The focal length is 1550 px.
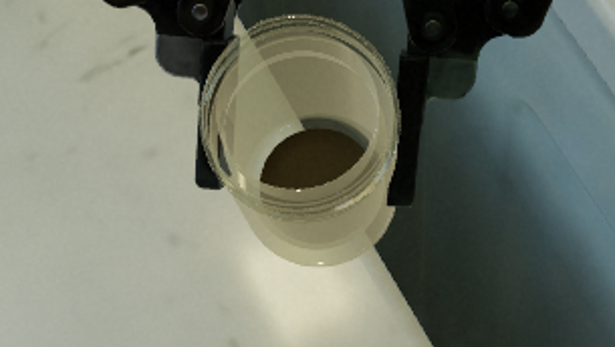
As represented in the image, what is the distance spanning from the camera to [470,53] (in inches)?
14.93

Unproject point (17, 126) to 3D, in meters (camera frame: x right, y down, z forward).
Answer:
(-0.120, -0.020, 0.638)

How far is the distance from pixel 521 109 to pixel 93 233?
7.68 inches

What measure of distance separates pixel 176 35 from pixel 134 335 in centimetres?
22.0

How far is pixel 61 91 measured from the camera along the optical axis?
25.42 inches

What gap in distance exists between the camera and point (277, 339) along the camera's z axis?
57.5 centimetres

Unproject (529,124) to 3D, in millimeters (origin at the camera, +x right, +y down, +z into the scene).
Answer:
(95, -21, 671)

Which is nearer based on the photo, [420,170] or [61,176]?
[61,176]

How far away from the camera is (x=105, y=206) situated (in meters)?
0.613

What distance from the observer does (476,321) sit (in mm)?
864

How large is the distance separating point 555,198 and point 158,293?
7.41 inches

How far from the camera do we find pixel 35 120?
63.9 centimetres

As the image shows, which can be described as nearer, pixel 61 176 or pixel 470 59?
pixel 470 59

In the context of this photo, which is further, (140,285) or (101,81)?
(101,81)

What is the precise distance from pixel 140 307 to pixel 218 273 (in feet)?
0.107

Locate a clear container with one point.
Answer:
[313, 83]

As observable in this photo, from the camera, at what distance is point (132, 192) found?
0.616 m

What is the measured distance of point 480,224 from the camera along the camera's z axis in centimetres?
78.7
